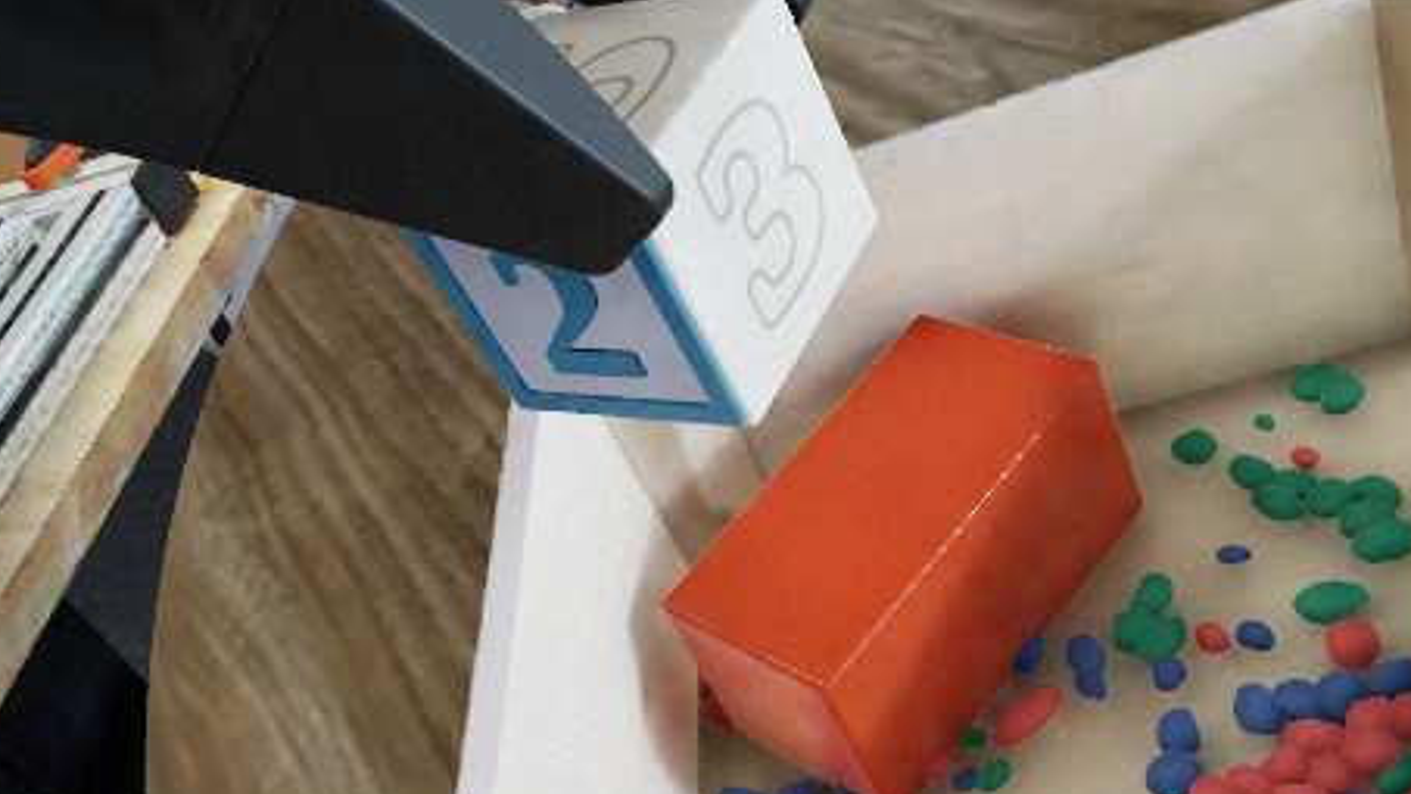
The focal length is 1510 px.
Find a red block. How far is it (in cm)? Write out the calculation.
Location: (876, 568)
Endpoints: (758, 740), (1062, 349)
Size in pixels = sqrt((1062 - 758)^2 + (740 - 349)^2) = 495 px
True size ≈ 6.6 cm
Distance from the camera = focal length * true size / size in pixels = 1510 * 6.6 / 495 = 20.1 cm
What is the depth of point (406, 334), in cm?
34.8
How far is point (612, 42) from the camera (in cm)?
14.5
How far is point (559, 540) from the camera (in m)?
0.19
